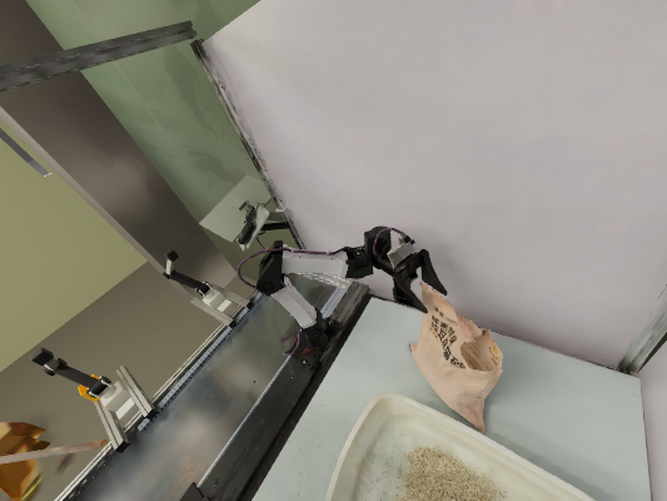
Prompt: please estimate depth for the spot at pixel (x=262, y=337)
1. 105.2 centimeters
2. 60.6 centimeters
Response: 1

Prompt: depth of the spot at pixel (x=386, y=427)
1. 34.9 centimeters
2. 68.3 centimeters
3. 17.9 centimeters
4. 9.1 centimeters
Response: 2

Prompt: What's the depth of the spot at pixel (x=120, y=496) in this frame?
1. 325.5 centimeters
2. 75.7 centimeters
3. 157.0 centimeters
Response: 2

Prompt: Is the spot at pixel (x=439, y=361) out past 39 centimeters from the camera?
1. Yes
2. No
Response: 1

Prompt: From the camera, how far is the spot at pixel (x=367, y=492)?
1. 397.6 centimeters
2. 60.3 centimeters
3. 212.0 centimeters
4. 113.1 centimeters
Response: 2

